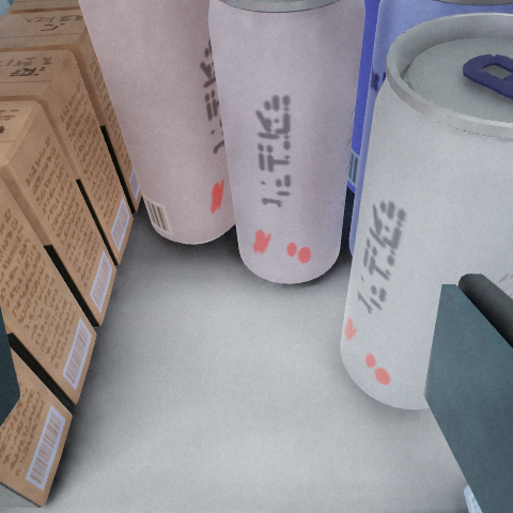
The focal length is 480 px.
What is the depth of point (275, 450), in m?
0.20
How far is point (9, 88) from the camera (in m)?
0.19
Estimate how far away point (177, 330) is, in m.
0.24
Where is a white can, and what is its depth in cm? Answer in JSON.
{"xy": [469, 162], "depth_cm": 10.3}
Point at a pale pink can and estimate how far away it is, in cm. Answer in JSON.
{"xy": [269, 56], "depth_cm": 15.0}
